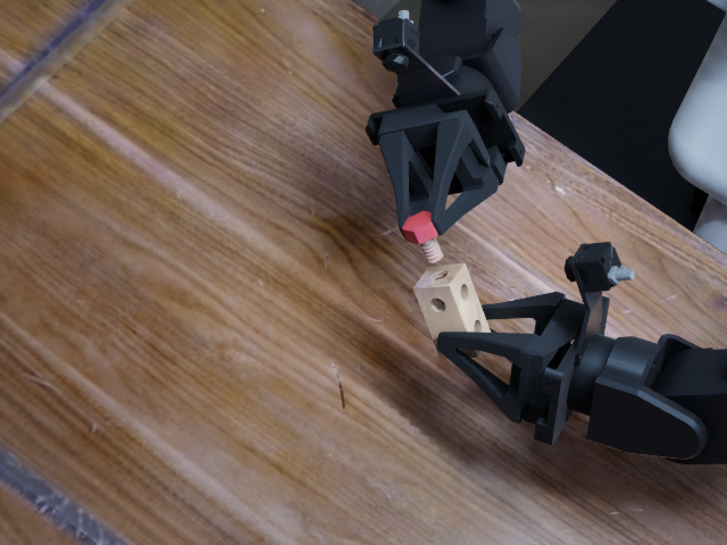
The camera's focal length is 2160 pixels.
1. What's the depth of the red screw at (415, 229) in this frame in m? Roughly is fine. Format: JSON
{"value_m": 1.5}
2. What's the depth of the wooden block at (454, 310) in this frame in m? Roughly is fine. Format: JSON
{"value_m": 1.5}
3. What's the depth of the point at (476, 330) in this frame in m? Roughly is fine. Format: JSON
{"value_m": 1.5}
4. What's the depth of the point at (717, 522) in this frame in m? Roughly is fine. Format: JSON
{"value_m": 1.6}
